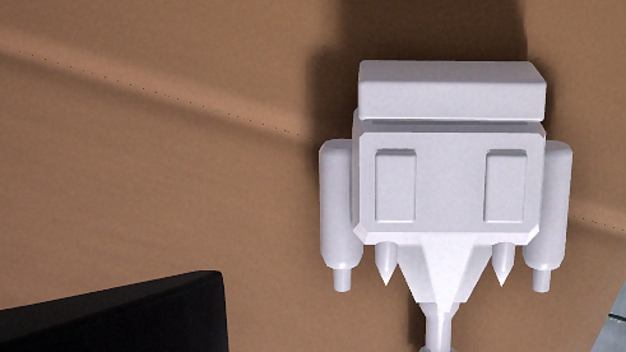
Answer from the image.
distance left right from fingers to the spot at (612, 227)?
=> Right 2.4 cm
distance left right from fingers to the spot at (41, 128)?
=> Left 5.9 cm
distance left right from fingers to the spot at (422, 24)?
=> Left 0.4 cm
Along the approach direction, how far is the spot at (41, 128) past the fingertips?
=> 4.4 cm
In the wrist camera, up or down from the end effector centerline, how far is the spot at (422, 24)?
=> Up 2.3 cm
